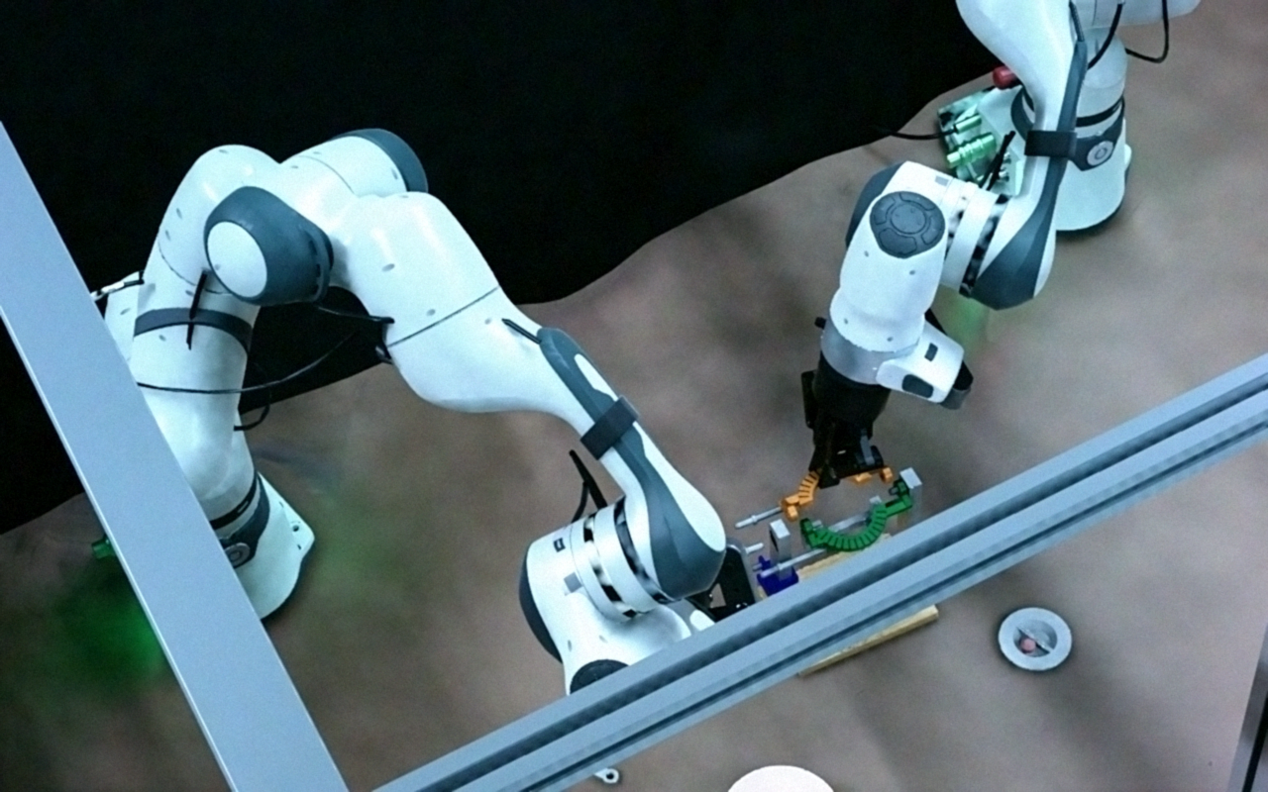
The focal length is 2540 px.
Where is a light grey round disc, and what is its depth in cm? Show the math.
Location: (1041, 629)
Edges: (998, 639), (1071, 639)
Apparent size = 1071 - 998 = 73 px
Actual size ≈ 7.5 cm
Depth = focal length × actual size / apparent size = 2540 × 7.5 / 73 = 261.0 cm
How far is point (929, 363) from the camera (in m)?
2.350
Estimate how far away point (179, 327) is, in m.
2.311
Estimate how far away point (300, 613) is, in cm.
269.5
